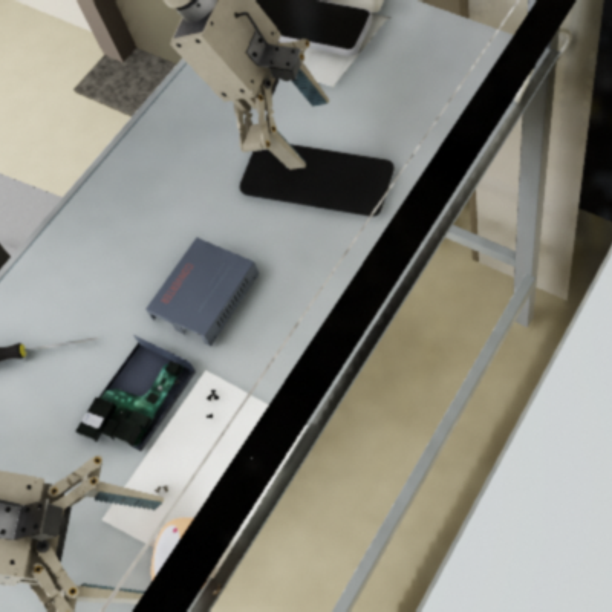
- Report the depth value at the grey enclosure cover.
A) 11 inches
B) 6 inches
C) 21 inches
D) 39 inches
- D
- Teleop here, how wide is the grey enclosure cover so I can set the jaws?
A) 2 inches
B) 1 inch
C) 3 inches
- C
